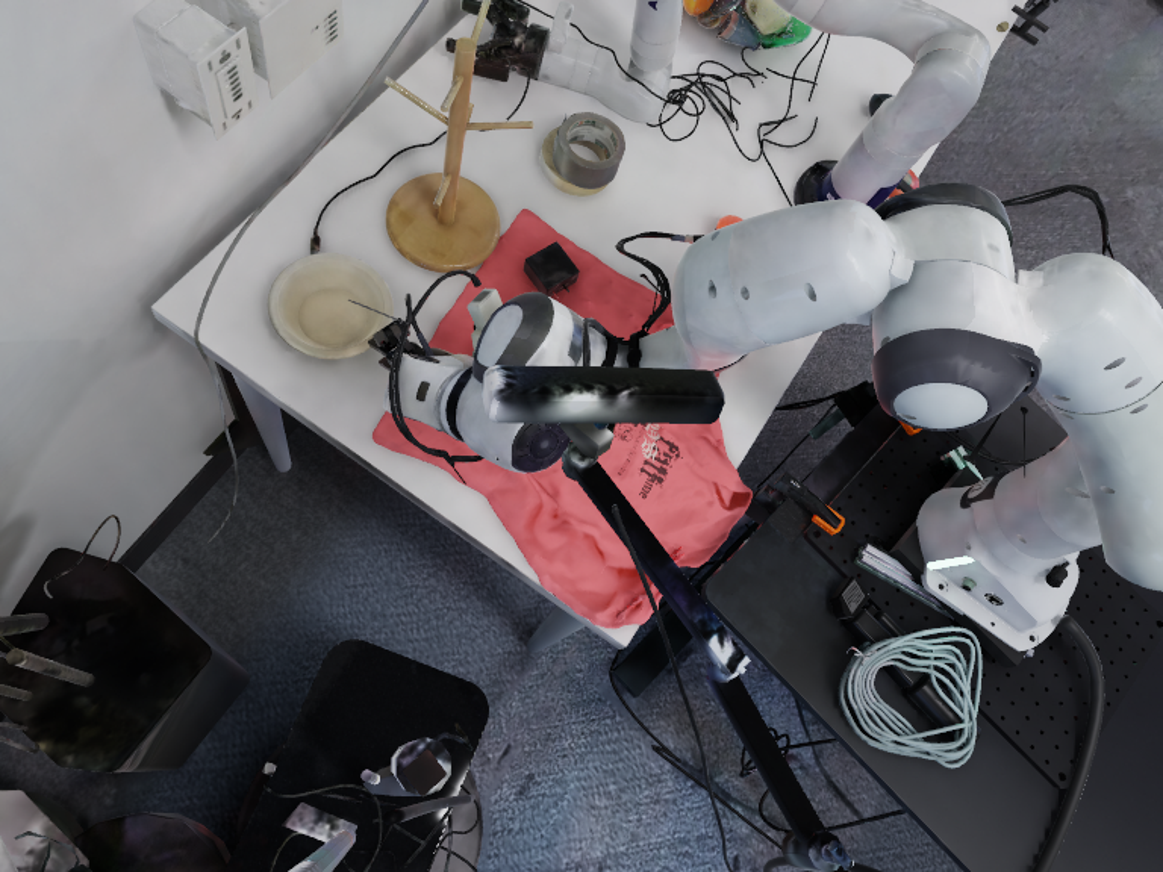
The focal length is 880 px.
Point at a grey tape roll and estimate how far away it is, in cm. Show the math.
Pixel: (577, 124)
Edges: (575, 184), (601, 115)
Size in pixels = sqrt((601 - 575)^2 + (184 - 115)^2) = 74 px
Actual size ≈ 11.2 cm
Depth = focal length * actual size / size in pixels = 880 * 11.2 / 74 = 133.2 cm
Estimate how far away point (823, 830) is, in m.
0.701
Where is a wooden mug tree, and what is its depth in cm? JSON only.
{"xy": [432, 217], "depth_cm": 127.2}
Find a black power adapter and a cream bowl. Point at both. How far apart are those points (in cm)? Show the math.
Black power adapter: at (554, 273), depth ≈ 124.8 cm
Cream bowl: at (299, 302), depth ≈ 119.4 cm
Difference across the image ≈ 34.9 cm
Depth difference = 124.8 - 119.4 = 5.4 cm
Straight-line distance = sqrt(difference across the image^2 + depth difference^2) = sqrt(34.9^2 + 5.4^2) = 35.3 cm
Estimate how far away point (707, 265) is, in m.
0.732
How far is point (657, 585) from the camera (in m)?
0.690
